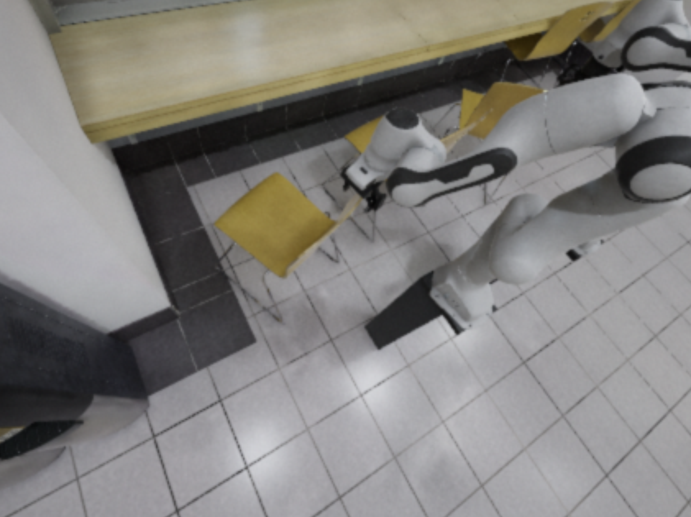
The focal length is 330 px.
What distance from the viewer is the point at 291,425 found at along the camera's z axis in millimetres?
1521

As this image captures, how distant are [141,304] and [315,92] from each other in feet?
5.570

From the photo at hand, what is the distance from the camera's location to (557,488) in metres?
1.685

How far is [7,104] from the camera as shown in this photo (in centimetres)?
52.4

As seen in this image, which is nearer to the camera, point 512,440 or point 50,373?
point 50,373

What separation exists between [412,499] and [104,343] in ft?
4.778

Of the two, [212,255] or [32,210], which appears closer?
[32,210]

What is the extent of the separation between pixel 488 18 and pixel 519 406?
7.144ft

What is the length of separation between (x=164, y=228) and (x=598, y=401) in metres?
2.553

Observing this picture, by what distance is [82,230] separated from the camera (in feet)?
2.563

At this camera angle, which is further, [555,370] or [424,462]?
[555,370]

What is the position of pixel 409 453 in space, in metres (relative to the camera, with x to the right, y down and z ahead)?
(0.286, 0.909, 1.593)

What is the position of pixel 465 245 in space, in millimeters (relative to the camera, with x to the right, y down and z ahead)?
(747, -88, 2175)

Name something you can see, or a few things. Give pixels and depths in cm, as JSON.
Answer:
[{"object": "wooden chair", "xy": [278, 215], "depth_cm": 145.0}]

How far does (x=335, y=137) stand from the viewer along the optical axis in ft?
7.649

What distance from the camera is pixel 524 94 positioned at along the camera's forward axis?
63.43 inches

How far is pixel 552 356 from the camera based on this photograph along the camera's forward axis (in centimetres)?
197.6

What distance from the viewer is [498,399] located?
5.906ft
